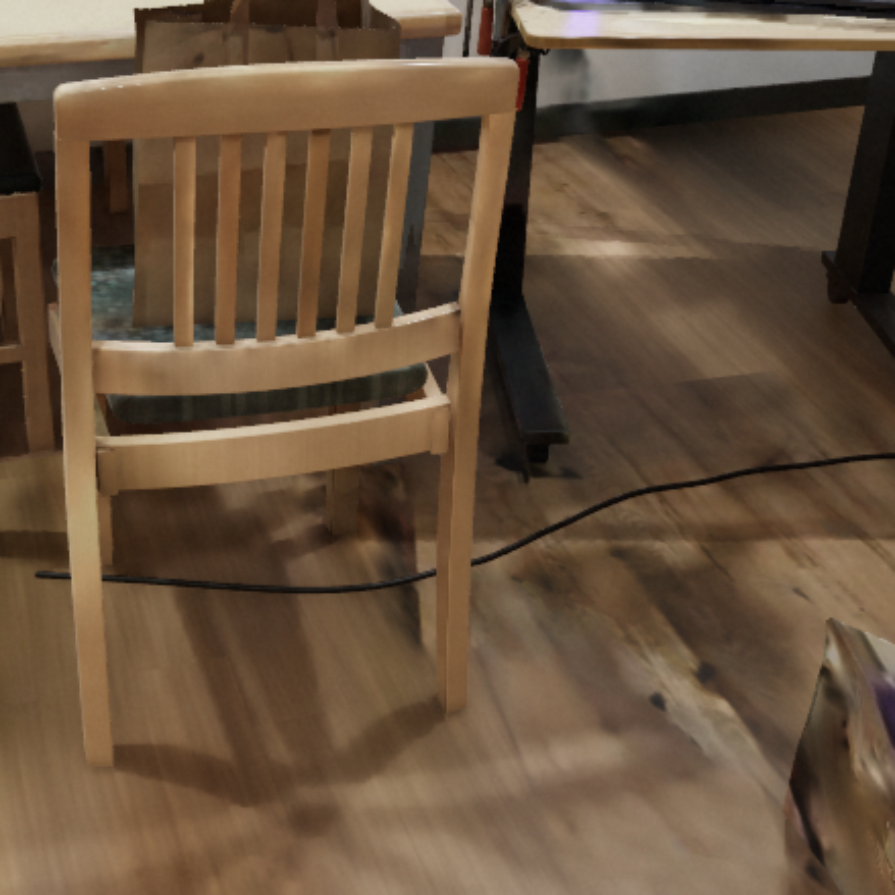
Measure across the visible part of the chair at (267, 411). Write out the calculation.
Physical span ≈ 47.9 cm
Edges: (63, 416), (480, 407)
Span in the image = √((480 - 63)² + (416 - 407)²) = 417 px
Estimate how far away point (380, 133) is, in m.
1.809
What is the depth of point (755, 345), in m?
2.821
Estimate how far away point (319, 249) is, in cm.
159.3
